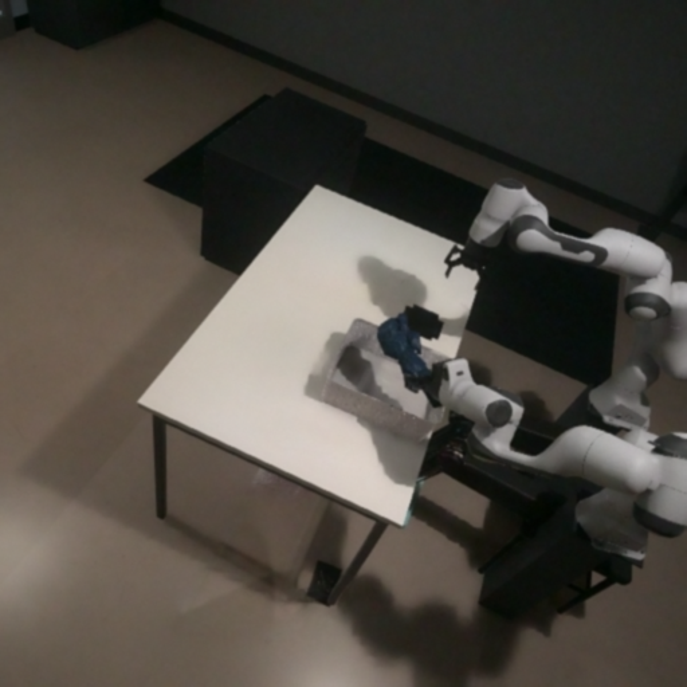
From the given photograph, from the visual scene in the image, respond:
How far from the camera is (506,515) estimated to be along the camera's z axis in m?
2.460

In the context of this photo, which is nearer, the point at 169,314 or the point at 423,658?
the point at 423,658

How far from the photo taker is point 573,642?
2.163m

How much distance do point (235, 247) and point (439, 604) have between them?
1919 millimetres

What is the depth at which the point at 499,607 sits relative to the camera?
212.6 cm

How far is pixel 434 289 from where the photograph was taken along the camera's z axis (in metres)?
2.167

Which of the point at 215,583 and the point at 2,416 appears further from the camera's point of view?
the point at 2,416

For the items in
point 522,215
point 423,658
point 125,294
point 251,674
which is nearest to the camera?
point 522,215

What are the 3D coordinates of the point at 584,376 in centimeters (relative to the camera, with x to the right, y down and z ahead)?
(135.4, 18.5, 314.9)

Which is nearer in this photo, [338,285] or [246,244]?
[338,285]

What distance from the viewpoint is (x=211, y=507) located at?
7.177ft

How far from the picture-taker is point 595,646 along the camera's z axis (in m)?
2.172

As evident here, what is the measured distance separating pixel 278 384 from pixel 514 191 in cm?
86.4

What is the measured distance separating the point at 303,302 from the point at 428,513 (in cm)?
108.6

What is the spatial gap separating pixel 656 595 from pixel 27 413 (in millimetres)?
2724

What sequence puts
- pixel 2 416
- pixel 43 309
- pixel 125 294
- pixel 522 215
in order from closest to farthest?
1. pixel 522 215
2. pixel 2 416
3. pixel 43 309
4. pixel 125 294

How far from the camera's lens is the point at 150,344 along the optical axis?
8.637ft

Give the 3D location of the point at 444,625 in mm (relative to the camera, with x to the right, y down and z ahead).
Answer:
(379, 1056, 2094)

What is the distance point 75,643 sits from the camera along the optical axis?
5.905ft

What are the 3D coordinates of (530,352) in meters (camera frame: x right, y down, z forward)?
(1.063, 0.050, 3.180)

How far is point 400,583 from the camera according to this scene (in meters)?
2.162

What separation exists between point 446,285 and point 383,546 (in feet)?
3.516

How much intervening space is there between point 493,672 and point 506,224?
5.239ft
